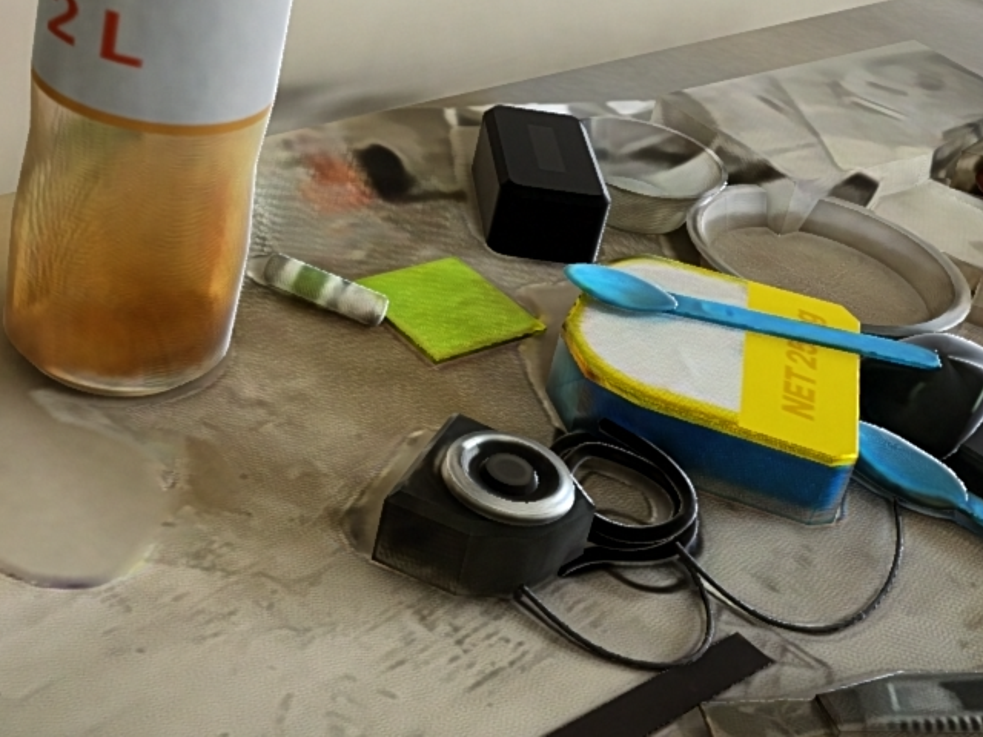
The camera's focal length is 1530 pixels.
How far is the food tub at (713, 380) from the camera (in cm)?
69.5
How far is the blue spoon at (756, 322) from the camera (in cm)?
74.1
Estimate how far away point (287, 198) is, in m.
0.87
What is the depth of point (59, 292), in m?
0.65
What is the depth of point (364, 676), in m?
0.55
